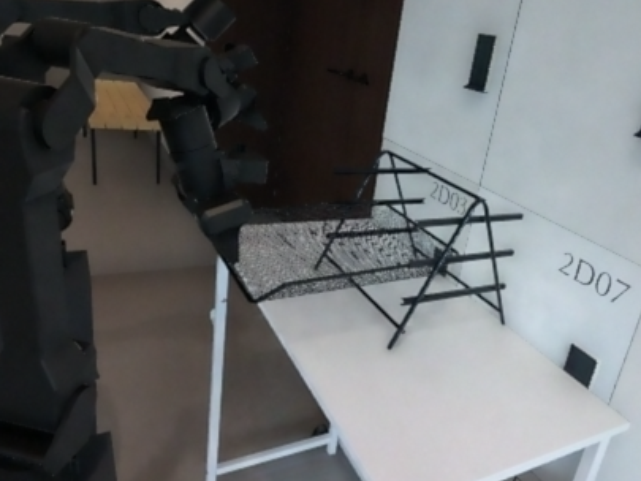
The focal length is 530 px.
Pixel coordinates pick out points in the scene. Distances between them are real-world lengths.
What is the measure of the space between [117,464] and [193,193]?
1174 mm

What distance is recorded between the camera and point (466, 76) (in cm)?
101.2

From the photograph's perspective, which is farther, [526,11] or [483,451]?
[526,11]

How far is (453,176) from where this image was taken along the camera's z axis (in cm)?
107.0

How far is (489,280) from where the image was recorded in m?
0.990

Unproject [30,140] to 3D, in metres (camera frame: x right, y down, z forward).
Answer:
(-0.203, -0.072, 0.404)

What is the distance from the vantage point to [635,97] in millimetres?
690

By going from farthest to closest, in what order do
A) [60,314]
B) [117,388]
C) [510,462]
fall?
[117,388] > [510,462] > [60,314]

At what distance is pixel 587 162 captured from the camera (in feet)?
2.523

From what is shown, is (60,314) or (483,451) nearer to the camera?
(60,314)

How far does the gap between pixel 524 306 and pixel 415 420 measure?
0.338 m

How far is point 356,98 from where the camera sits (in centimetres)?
238.2

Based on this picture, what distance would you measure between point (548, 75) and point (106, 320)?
191.7 centimetres

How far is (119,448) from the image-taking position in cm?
162.3

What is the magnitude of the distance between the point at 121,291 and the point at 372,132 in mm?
1279

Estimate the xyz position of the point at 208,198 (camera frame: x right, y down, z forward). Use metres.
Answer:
(-0.140, -0.054, 0.701)

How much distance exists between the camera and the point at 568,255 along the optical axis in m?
0.815

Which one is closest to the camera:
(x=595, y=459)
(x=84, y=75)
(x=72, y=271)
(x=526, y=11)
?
(x=84, y=75)

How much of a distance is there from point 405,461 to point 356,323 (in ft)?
0.990

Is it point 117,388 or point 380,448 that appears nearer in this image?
point 380,448

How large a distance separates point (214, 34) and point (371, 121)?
144.3cm

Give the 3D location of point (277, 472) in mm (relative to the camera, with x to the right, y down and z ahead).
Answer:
(-115, 661, 1579)

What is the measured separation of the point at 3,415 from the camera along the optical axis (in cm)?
52.0
